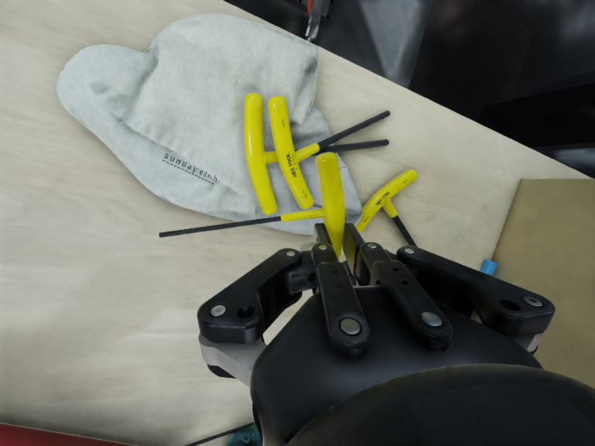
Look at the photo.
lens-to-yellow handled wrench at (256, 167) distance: 256 mm.
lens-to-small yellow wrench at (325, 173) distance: 145 mm.
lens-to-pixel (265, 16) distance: 375 mm.
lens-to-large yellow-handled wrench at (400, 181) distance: 344 mm.
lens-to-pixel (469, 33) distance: 1344 mm.
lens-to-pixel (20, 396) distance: 263 mm.
